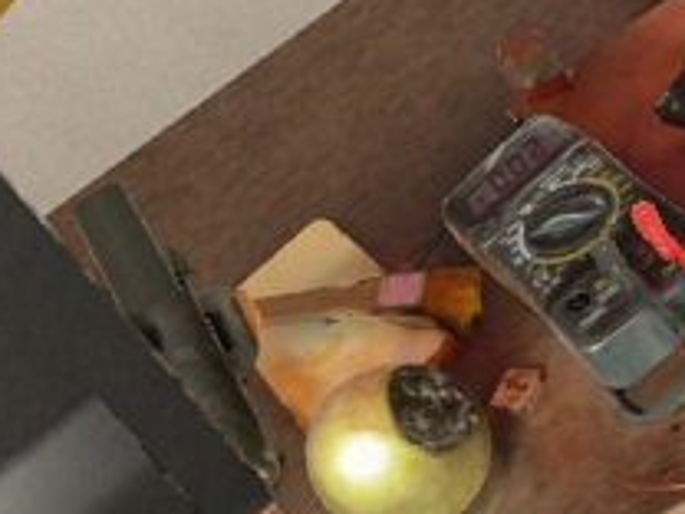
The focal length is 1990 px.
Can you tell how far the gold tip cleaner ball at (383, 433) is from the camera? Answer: about 0.767 m
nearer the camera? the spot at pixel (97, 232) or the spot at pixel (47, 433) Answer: the spot at pixel (47, 433)
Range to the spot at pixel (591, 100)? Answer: about 0.888 m
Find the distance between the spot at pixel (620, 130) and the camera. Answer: about 0.866 m
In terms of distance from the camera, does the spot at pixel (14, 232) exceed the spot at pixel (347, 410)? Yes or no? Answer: no
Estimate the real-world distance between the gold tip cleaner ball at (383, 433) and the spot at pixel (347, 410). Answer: about 0.021 m
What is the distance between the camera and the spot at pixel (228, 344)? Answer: about 0.794 m
